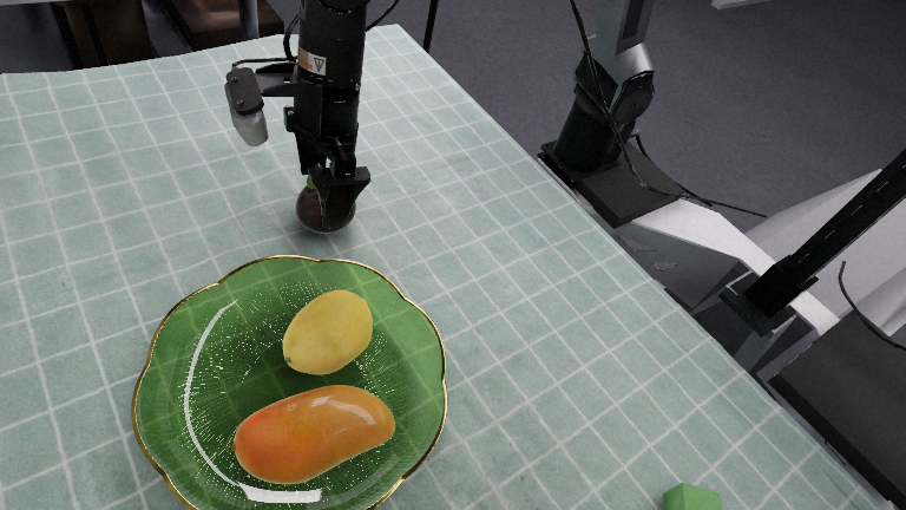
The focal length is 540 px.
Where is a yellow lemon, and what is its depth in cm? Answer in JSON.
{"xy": [313, 334], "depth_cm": 43.9}
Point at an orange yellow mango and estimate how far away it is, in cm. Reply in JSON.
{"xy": [280, 427], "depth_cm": 39.2}
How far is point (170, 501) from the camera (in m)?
0.399
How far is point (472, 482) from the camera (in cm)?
45.0
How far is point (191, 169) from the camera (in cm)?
61.6
